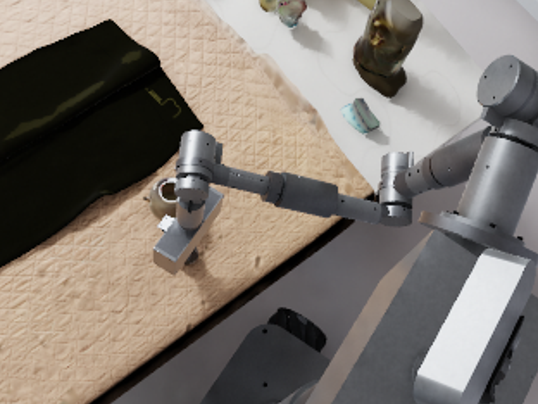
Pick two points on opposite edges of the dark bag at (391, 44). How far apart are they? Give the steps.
Actual size ~ 11.3 cm
Edge pixels: (364, 30), (409, 53)
Size in pixels = sqrt((409 - 364)**2 + (53 - 30)**2) = 51 px
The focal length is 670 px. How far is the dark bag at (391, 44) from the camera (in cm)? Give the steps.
Depth = focal length * actual size / size in pixels = 670 * 11.3 / 51 = 148.5 cm
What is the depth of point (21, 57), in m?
1.37
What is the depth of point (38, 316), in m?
1.22
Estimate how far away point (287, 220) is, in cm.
140.5
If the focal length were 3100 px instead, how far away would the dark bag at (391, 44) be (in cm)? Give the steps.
Depth = focal length * actual size / size in pixels = 3100 * 11.3 / 51 = 686.9 cm
